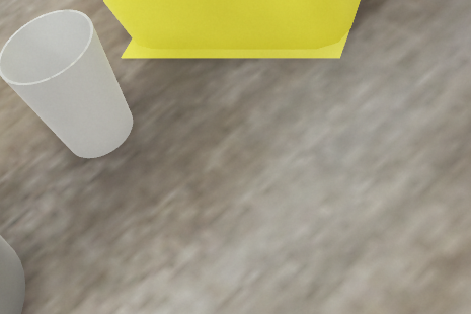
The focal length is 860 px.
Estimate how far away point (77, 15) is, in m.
0.317
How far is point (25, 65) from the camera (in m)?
0.326
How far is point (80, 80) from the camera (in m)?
0.303
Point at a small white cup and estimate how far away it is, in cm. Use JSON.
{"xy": [54, 67], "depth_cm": 33.5}
